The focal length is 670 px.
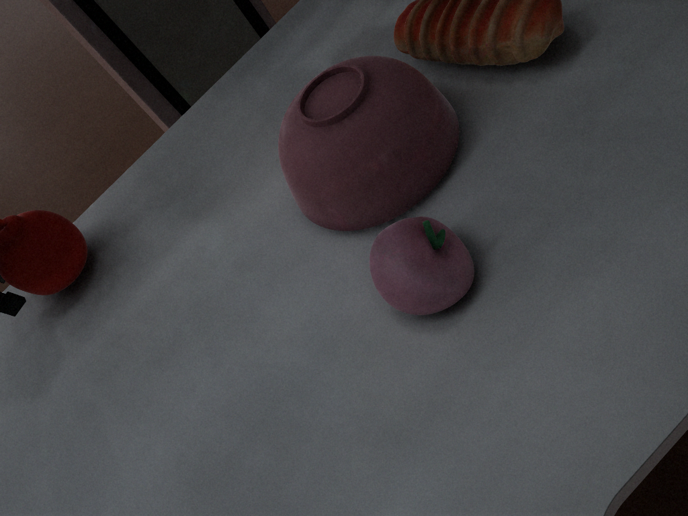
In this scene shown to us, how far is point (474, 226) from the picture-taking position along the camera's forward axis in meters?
0.461

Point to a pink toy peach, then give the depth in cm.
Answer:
[417,272], 41.2 cm

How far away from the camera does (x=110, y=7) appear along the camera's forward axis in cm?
85.5

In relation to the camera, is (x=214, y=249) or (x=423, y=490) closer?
(x=423, y=490)

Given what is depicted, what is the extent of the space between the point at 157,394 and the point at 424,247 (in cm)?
24.6

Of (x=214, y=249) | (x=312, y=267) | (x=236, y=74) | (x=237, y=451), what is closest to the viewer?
(x=237, y=451)

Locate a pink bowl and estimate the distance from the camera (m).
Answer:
[361, 107], 0.477 m

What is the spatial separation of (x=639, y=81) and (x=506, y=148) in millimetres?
99

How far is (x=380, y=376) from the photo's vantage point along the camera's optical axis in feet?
1.417

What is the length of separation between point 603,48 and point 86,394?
49.2 centimetres

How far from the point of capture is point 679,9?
1.572ft

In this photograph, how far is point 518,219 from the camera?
17.61 inches

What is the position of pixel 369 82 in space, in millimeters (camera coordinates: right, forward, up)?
(18, 487, 128)

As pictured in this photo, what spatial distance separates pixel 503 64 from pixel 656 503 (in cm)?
76.5

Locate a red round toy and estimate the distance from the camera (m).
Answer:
[43, 251], 0.610 m

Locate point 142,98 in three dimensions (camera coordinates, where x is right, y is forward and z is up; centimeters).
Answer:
(-28.3, 93.5, 22.4)

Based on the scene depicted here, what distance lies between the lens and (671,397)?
34.4 centimetres

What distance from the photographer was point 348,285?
1.595ft

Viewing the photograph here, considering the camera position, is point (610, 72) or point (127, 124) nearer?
point (610, 72)

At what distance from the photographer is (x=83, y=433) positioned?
0.533 metres
